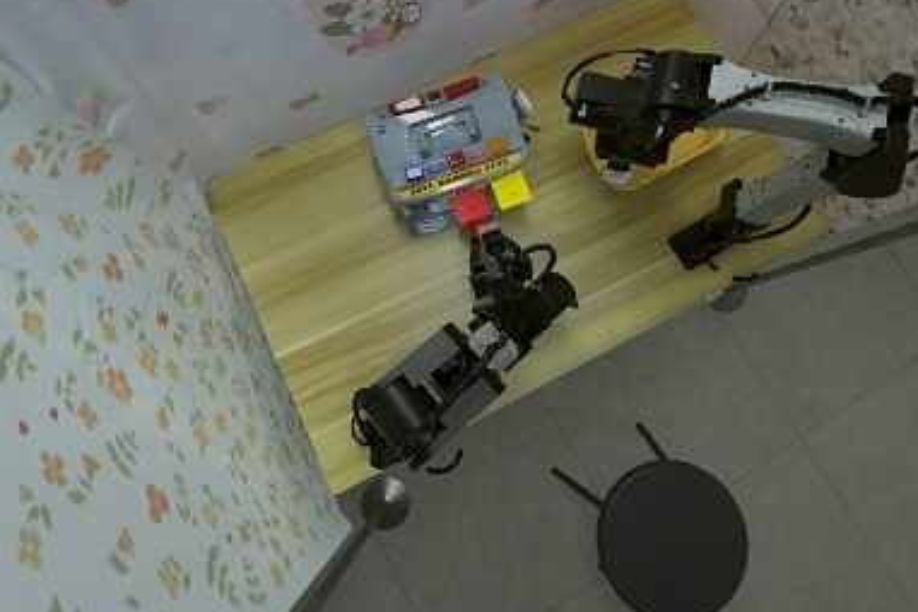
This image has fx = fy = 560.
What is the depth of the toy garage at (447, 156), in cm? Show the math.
Physical span ≈ 23.0 cm
Edges: (385, 178), (522, 132)
Span in pixels = sqrt((522 - 385)^2 + (178 - 132)^2) = 145 px
Depth = focal length * physical span / span in pixels = 560 * 23.0 / 145 = 88.8 cm
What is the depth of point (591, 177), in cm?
103.4
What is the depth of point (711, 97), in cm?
59.3
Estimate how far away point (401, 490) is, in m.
1.592
